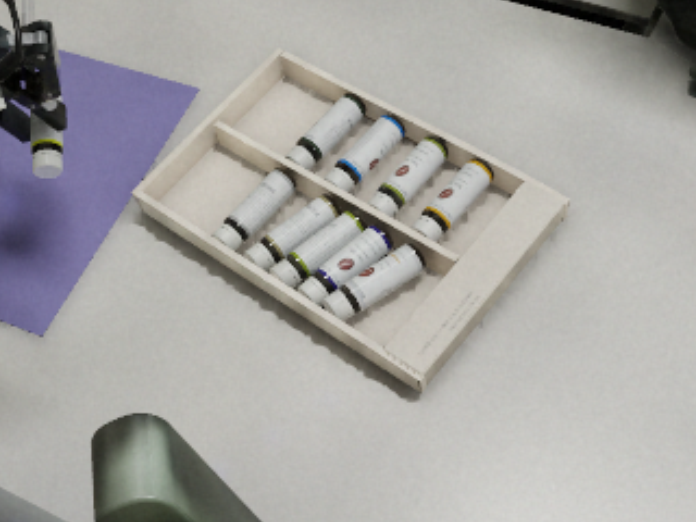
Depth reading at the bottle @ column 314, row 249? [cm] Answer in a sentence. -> The bottle @ column 314, row 249 appears at a camera distance of 99.2 cm.
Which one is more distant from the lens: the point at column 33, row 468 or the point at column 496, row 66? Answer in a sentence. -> Comparing the point at column 33, row 468 with the point at column 496, row 66, the object at greater depth is the point at column 496, row 66.
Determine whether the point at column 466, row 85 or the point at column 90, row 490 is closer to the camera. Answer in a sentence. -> In the depth comparison of the point at column 466, row 85 and the point at column 90, row 490, the closer one is the point at column 90, row 490.
